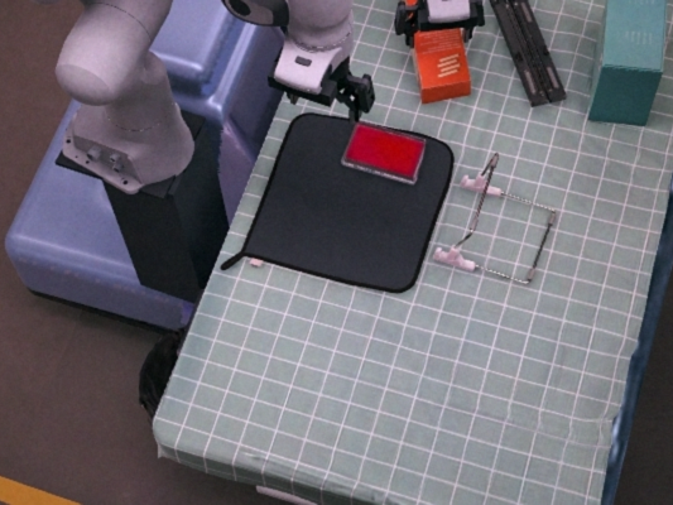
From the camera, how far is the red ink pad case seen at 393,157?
2.28 meters
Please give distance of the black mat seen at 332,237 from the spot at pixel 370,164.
0.15 meters
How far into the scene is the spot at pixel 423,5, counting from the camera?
2.19 meters
